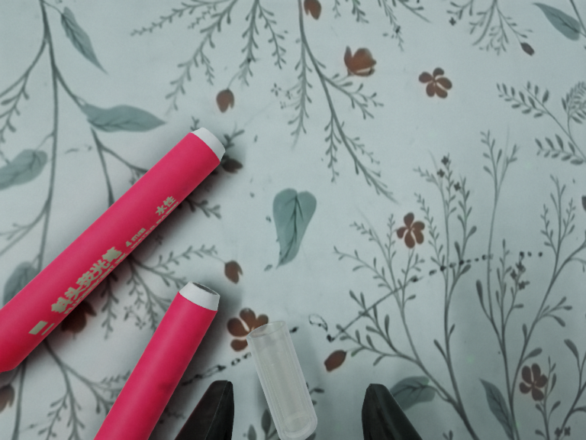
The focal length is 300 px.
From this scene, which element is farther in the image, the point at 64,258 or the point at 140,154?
the point at 140,154

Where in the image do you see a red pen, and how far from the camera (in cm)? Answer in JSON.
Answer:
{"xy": [156, 377], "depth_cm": 9.3}

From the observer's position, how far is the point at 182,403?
0.351ft

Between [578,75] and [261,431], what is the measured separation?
239 mm

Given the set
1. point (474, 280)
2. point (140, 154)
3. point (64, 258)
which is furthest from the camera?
point (474, 280)

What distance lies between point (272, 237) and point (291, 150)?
38 millimetres

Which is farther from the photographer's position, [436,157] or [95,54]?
[436,157]

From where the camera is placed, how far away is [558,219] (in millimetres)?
151

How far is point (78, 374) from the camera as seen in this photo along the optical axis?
102 millimetres

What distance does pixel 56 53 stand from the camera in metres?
0.112

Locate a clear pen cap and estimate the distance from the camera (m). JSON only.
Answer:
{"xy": [278, 352], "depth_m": 0.100}

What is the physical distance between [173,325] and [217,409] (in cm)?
3.1

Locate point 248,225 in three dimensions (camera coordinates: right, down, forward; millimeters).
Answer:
(-18, 2, 119)

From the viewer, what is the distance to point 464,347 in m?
0.132

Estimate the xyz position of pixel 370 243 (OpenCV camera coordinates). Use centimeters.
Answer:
(3.3, 1.0, 12.9)

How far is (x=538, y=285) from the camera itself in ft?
0.471

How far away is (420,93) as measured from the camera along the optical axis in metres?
0.143

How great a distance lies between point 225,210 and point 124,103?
0.184 ft

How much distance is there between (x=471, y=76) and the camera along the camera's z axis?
0.493 ft
